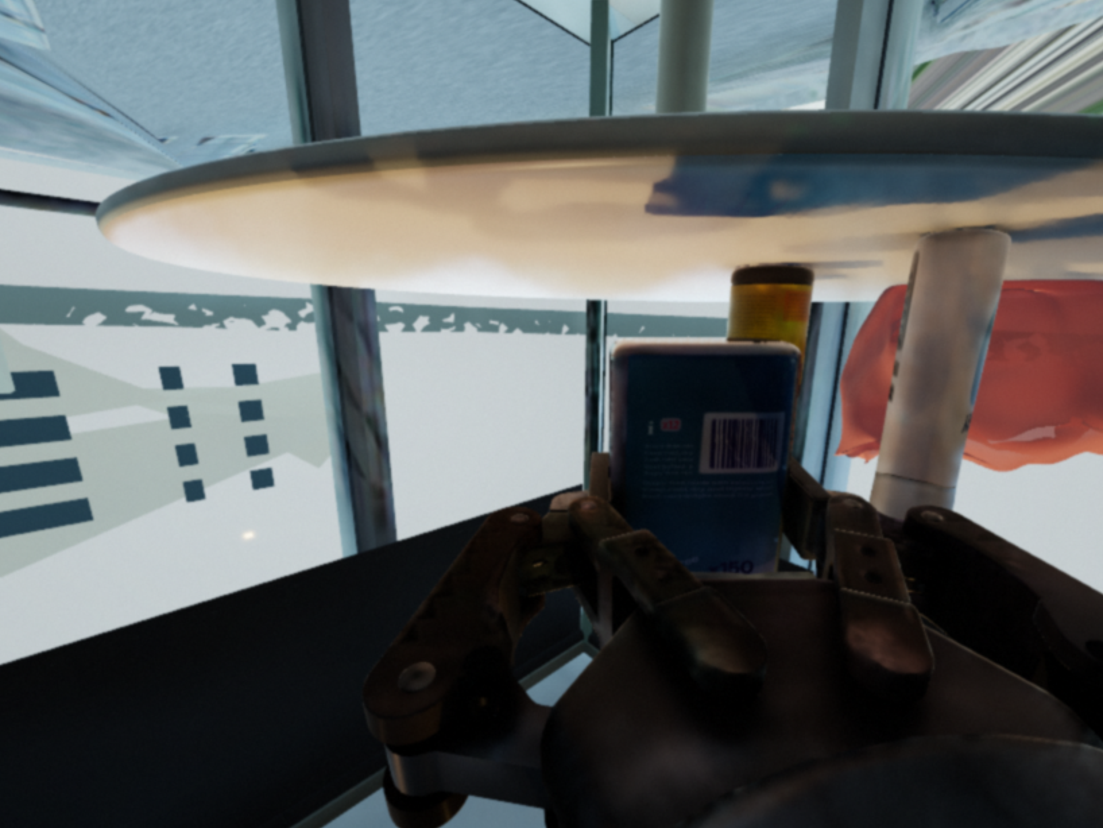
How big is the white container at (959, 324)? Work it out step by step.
Physical size ~ 8.9 cm
Edges: (913, 478), (966, 229)
Apparent size = sqrt((966 - 913)**2 + (478 - 229)**2) = 255 px
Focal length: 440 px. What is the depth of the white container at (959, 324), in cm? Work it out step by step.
Distance from the camera = focal length * physical size / apparent size = 440 * 8.9 / 255 = 15.4 cm
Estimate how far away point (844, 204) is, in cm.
12.2
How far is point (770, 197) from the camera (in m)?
0.116
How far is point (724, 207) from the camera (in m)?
0.127
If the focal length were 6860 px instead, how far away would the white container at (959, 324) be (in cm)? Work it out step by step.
Distance from the camera = focal length * physical size / apparent size = 6860 * 8.9 / 255 = 239.4 cm
